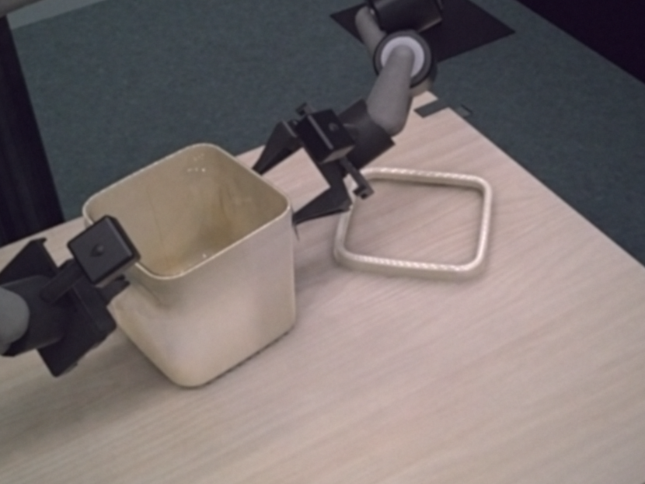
3D dist the cream plastic bin located at <268, 301> to the spot at pixel <428, 214>: 10 in.
farther target (the spot at pixel <428, 214>, the spot at pixel <214, 364>): The spot at pixel <428, 214>.
the spot at pixel <124, 162> or the spot at pixel <299, 308> in front: The spot at pixel <299, 308>.
viewer distance to the cream plastic bin located at <268, 301>: 38 in.
closer to viewer the spot at pixel <402, 224> vs the spot at pixel <315, 416>: The spot at pixel <315, 416>.
camera depth of the spot at pixel <397, 76>: 37 in.
the spot at pixel <402, 224> to the spot at pixel <315, 416> straight line: 11 in.
